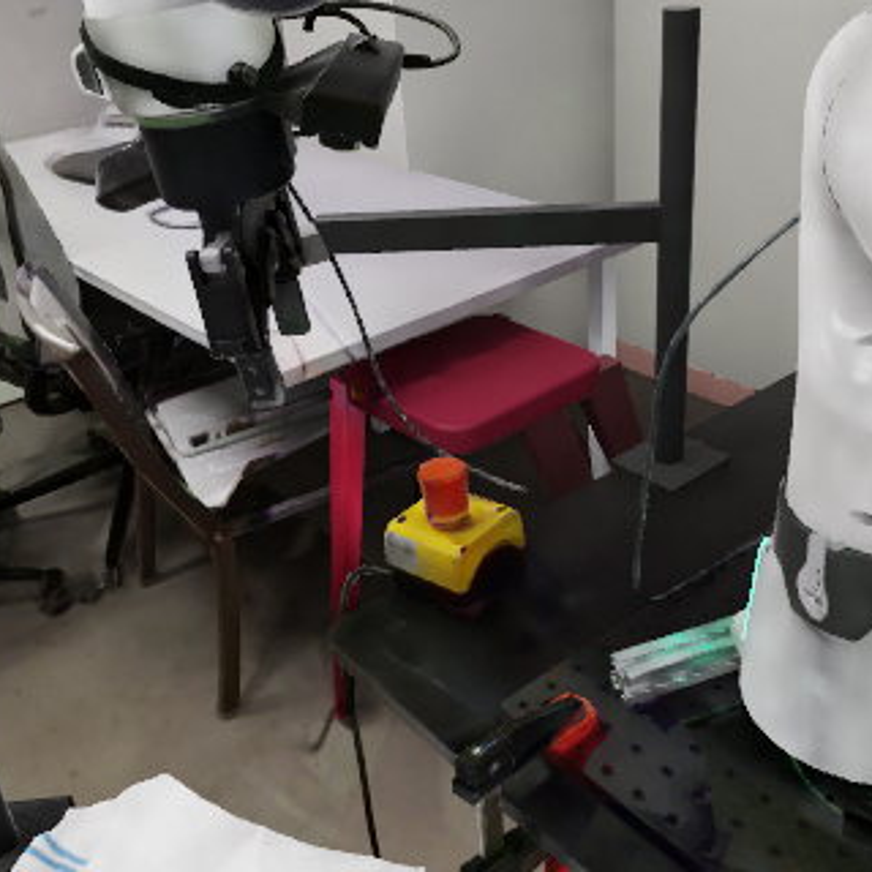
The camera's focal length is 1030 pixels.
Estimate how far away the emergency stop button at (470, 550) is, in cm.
79.5
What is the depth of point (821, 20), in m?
2.172
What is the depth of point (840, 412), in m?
0.494
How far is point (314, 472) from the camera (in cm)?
258.7
